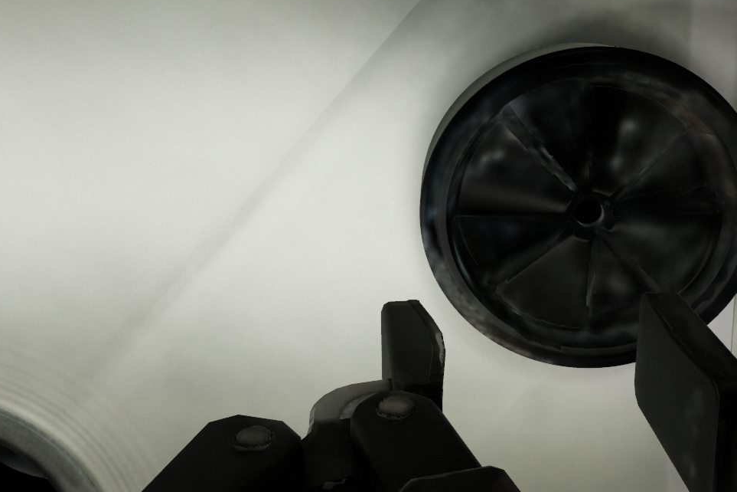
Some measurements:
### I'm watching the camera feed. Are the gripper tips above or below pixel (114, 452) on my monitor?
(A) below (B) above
(B) above

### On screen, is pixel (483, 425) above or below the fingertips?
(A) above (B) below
(B) below

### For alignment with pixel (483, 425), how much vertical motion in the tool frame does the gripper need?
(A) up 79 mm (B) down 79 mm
(B) down 79 mm

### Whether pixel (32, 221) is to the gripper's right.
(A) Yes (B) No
(B) No

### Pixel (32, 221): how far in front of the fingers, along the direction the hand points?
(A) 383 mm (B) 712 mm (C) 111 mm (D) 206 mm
(C) 111 mm

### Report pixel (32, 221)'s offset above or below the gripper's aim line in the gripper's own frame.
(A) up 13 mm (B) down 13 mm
(B) down 13 mm

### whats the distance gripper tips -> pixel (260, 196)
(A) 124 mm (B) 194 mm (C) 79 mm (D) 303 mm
(A) 124 mm

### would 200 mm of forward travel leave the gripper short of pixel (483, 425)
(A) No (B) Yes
(A) No

